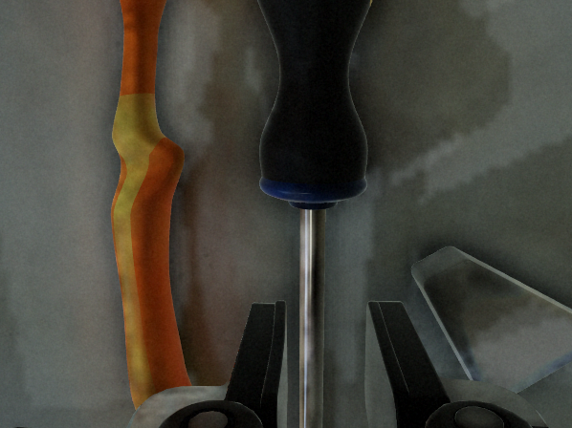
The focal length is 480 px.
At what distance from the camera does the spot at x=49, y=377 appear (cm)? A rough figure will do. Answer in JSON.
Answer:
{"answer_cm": 12}
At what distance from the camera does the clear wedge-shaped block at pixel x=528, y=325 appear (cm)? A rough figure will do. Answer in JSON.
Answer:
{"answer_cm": 10}
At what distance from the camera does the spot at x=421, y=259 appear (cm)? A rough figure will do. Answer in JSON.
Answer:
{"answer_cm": 12}
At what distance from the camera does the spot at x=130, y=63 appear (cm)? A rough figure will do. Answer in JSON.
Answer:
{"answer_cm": 9}
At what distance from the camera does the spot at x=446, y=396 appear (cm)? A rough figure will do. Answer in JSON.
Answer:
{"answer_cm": 6}
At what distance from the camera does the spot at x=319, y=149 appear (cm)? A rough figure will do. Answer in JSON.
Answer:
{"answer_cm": 9}
